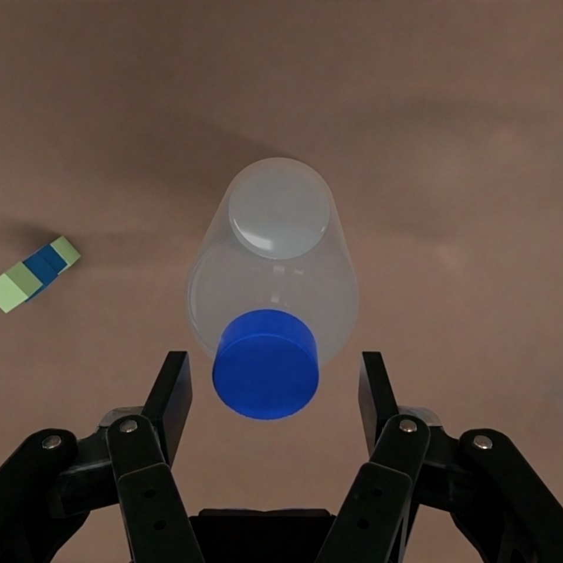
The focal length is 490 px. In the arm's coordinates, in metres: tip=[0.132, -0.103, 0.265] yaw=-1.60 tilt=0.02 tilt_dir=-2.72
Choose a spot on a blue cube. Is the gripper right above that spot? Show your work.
Blue cube: pixel (44, 270)
Where the gripper would land: (284, 215)
Offset right in the image ≈ -0.157 m
Offset up in the image ≈ -0.025 m
Image right, in the arm's axes = (cos(yaw), sin(yaw)) = (cos(-1.60), sin(-1.60)) = (-0.029, -1.000)
Image up, in the arm's axes = (-sin(yaw), cos(yaw)) = (1.000, -0.029)
Move = offset right * image right + offset up * image up = -0.157 * (-0.029, -1.000) + (-0.025) * (1.000, -0.029) = (-0.020, 0.158) m
Target = tip + move = (0.132, -0.103) + (-0.020, 0.158) = (0.112, 0.055) m
Length of the move = sqrt((-0.020)^2 + 0.158^2) = 0.159 m
Lined up (within 0.02 m)? 0.159 >= 0.02, so no
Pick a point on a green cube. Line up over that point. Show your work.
Green cube: pixel (8, 295)
Where the gripper would land: (284, 215)
Offset right in the image ≈ -0.165 m
Offset up in the image ≈ -0.027 m
Image right, in the arm's axes = (cos(yaw), sin(yaw)) = (cos(-1.60), sin(-1.60)) = (-0.029, -1.000)
Image up, in the arm's axes = (-sin(yaw), cos(yaw)) = (1.000, -0.029)
Move = offset right * image right + offset up * image up = -0.165 * (-0.029, -1.000) + (-0.027) * (1.000, -0.029) = (-0.022, 0.166) m
Target = tip + move = (0.132, -0.103) + (-0.022, 0.166) = (0.110, 0.063) m
Length of the move = sqrt((-0.022)^2 + 0.166^2) = 0.167 m
Lined up already (within 0.02 m)? 0.167 >= 0.02, so no
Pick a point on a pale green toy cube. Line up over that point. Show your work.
Pale green toy cube: pixel (71, 253)
Where the gripper would land: (284, 215)
Offset right in the image ≈ -0.156 m
Offset up in the image ≈ -0.028 m
Image right, in the arm's axes = (cos(yaw), sin(yaw)) = (cos(-1.60), sin(-1.60)) = (-0.029, -1.000)
Image up, in the arm's axes = (-sin(yaw), cos(yaw)) = (1.000, -0.029)
Move = offset right * image right + offset up * image up = -0.156 * (-0.029, -1.000) + (-0.028) * (1.000, -0.029) = (-0.023, 0.157) m
Target = tip + move = (0.132, -0.103) + (-0.023, 0.157) = (0.109, 0.054) m
Length of the move = sqrt((-0.023)^2 + 0.157^2) = 0.159 m
Lined up already (within 0.02 m)? 0.159 >= 0.02, so no
